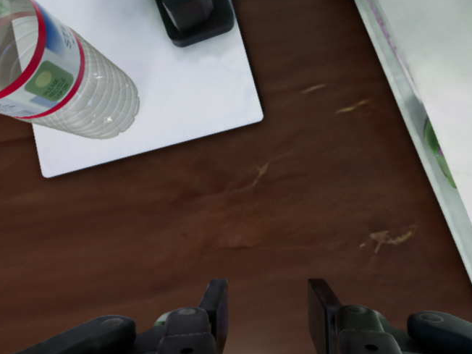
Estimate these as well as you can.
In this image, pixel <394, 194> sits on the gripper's right.
